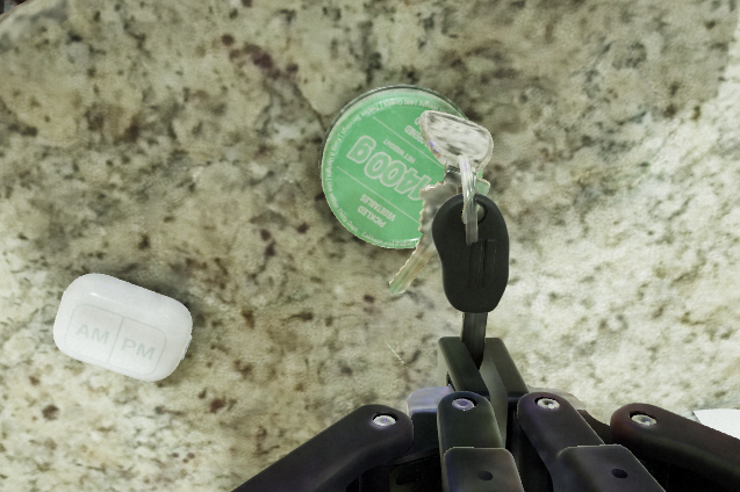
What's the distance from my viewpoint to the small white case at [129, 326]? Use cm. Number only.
25.2

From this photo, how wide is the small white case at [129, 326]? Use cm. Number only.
5.9

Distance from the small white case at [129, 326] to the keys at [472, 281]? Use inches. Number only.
6.9

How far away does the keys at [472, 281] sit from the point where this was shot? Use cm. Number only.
14.7

